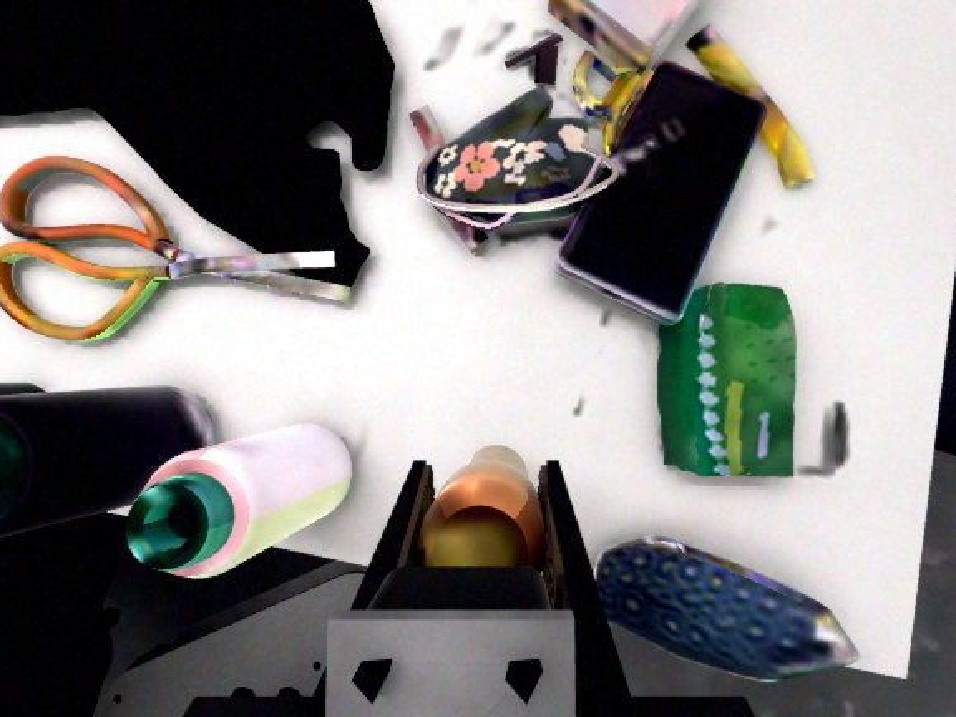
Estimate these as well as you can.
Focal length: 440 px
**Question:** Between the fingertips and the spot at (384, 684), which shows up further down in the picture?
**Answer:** The spot at (384, 684)

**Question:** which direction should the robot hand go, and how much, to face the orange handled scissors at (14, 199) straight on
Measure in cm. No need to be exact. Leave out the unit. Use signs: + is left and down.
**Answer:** (+29, -9)

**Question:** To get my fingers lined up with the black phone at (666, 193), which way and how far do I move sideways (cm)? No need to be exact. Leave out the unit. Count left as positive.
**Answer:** -10

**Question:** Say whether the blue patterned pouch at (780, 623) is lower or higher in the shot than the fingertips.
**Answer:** Lower

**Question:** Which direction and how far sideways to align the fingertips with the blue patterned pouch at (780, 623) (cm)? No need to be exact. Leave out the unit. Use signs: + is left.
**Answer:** -15

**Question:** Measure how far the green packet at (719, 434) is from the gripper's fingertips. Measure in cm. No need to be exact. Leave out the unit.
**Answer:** 15

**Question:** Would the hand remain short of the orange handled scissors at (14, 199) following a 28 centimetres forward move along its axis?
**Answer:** No

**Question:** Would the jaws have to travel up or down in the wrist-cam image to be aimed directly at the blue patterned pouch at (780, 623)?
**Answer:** down

